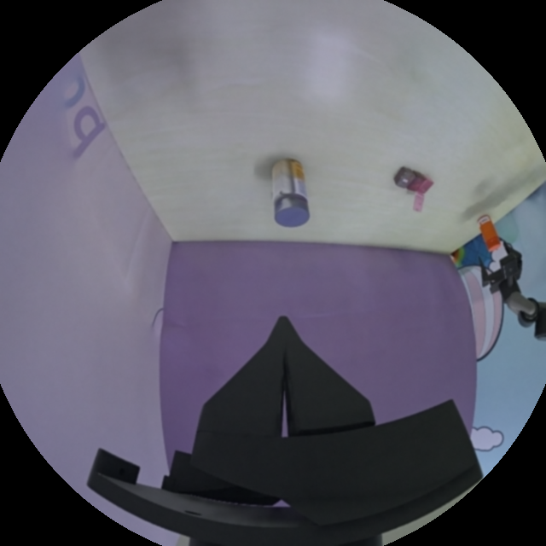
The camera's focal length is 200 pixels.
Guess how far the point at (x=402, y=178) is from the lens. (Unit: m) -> Roughly 0.294 metres
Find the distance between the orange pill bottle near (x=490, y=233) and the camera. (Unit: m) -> Roughly 0.341 metres
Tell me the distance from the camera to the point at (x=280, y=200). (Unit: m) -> Roughly 0.276 metres
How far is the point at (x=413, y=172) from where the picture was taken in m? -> Roughly 0.284 metres
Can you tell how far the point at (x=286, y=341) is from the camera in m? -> Roughly 0.079 metres
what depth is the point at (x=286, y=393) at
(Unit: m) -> Roughly 0.086 metres
